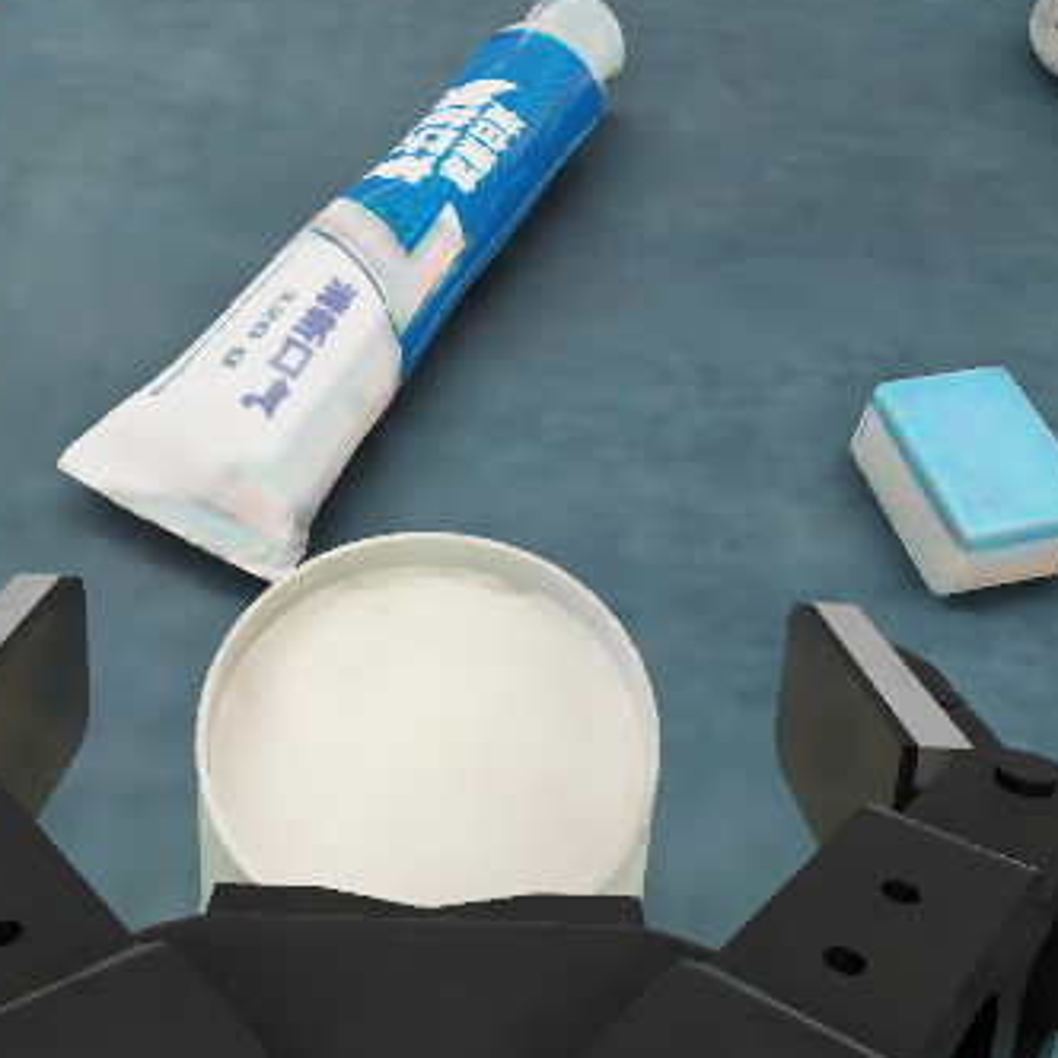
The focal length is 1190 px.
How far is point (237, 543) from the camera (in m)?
0.239
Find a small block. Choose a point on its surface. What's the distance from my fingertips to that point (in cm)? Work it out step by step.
Where the fingertips would meet: at (437, 641), depth ≈ 15.3 cm
Small block: at (970, 447), depth ≈ 24.8 cm
Forward = object depth − fingertip depth = 24.8 − 15.3 = 9.5 cm
Right of the fingertips ≈ 10.8 cm
Down from the fingertips ≈ -2.4 cm
Straight-line distance = √(forward² + right² + down²) = √(9.5² + 10.8² + (-2.4)²) = 14.6 cm
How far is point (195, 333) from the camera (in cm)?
29.2
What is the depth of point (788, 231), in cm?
32.7
